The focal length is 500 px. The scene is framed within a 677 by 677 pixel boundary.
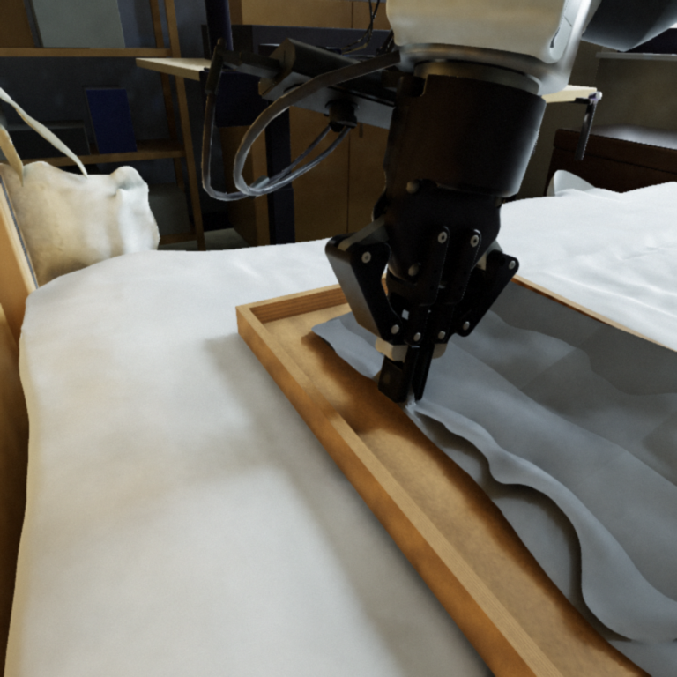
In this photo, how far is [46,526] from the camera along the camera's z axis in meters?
0.253

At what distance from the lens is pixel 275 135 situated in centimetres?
158.3

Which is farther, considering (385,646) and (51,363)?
(51,363)

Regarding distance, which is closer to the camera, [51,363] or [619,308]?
[51,363]

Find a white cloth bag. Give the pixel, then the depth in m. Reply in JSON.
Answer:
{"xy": [68, 242], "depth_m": 0.546}

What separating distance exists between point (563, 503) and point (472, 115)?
0.186 metres

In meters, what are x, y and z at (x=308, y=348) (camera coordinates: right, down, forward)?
(-0.023, 0.008, 0.378)

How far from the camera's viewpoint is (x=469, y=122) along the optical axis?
8.93 inches

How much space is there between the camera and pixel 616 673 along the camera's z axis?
0.609 feet

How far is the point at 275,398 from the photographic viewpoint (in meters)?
0.337

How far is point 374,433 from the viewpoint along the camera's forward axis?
0.976ft

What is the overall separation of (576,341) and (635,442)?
8.9cm

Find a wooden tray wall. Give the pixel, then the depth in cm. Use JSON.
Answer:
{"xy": [312, 298], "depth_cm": 42.3}

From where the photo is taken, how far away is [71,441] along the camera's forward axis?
305 millimetres

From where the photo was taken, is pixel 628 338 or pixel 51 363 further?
pixel 51 363

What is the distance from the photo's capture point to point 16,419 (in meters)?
0.473

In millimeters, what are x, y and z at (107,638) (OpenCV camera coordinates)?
(-92, 120, 200)

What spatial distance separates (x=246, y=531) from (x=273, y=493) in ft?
0.093

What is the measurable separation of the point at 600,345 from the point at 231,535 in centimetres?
25.5
